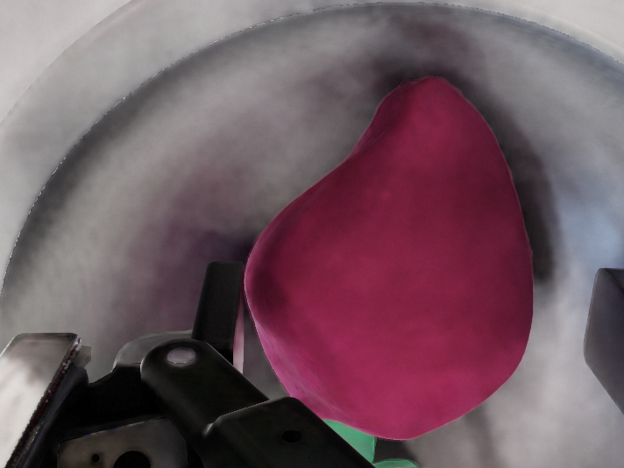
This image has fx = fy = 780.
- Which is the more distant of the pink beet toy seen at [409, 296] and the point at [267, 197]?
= point at [267, 197]
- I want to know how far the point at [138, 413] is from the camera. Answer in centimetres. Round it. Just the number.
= 11
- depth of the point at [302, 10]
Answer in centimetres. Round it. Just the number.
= 12
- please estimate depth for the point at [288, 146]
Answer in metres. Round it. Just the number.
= 0.18
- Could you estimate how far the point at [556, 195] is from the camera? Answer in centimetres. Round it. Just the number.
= 18
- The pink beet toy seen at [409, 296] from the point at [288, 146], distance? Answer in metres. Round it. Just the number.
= 0.05
